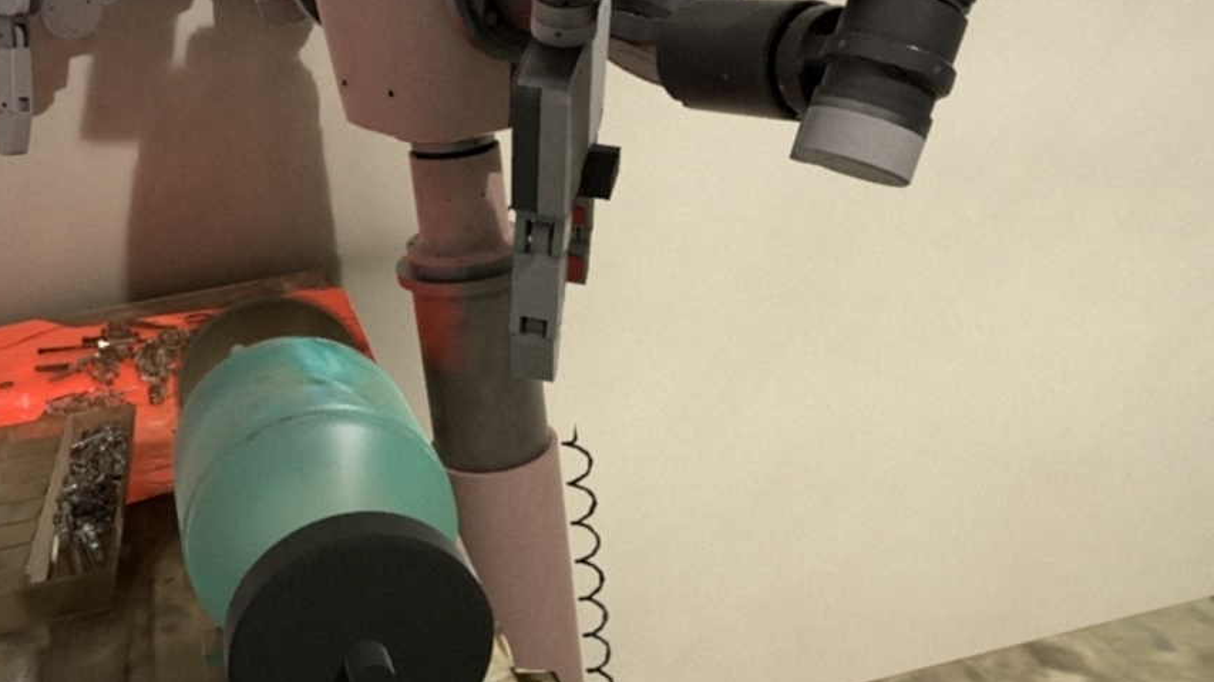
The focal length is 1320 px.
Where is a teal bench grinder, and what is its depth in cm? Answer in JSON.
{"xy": [305, 449], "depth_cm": 82.4}
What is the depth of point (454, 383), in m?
1.476
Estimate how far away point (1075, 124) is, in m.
2.095
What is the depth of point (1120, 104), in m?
2.101
